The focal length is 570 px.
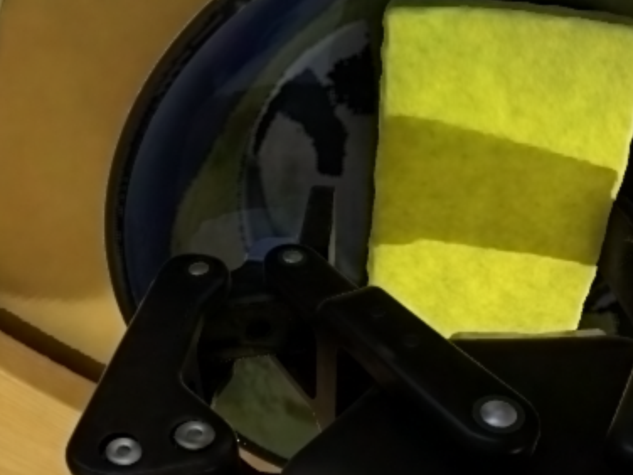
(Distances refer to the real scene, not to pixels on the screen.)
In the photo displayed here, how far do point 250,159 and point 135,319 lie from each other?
0.278 feet

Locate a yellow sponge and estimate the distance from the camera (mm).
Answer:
(482,174), 147 mm

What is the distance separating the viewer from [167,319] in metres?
0.098

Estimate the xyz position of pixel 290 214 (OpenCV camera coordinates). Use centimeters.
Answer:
(-0.8, -0.7, 18.6)

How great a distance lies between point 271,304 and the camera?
4.51 inches

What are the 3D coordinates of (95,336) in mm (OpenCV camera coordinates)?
(-103, 48, 253)

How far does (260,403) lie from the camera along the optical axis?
0.181 m

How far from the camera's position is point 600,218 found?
0.147 m

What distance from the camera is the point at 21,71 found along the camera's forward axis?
0.591 ft

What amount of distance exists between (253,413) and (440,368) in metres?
0.111

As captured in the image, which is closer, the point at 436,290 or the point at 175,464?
the point at 175,464

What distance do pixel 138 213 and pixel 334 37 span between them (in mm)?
70

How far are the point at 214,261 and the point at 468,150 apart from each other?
7.2 cm

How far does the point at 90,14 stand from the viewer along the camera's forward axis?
16.6 centimetres

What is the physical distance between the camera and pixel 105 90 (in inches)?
7.15

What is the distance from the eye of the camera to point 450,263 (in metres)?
0.163
